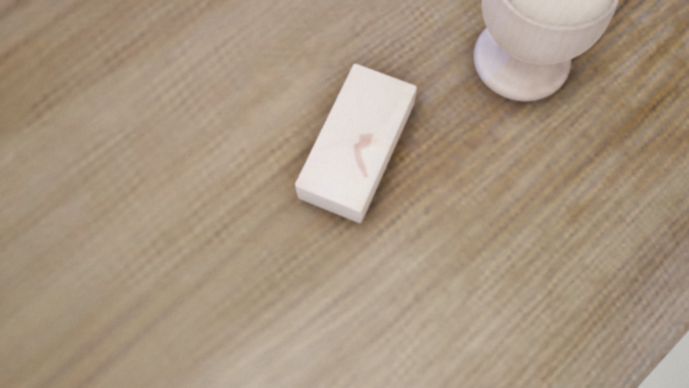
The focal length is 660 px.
please estimate depth for the spot at pixel (x=624, y=22)
Answer in millimeters.
303 mm
Between the flat wooden block near (x=338, y=183) and the wooden egg cup near (x=504, y=64), how far is it? Answer in millimeters.
92 mm
Checking: how far is the spot at pixel (x=195, y=12) from the spot at pixel (x=43, y=301)? Answer in millimeters.
145 mm
How far apart are the spot at pixel (x=481, y=357) and the spot at pixel (x=252, y=229) in real space, point to point? Answer in millimeters.
104 mm
Could you work out the distance between the spot at pixel (x=390, y=172) and the spot at pixel (x=590, y=370)? Answer in millimeters.
109 mm
How far does the camera sit from the flat wooden block near (x=338, y=183)? Answer in millimeters.
260 mm
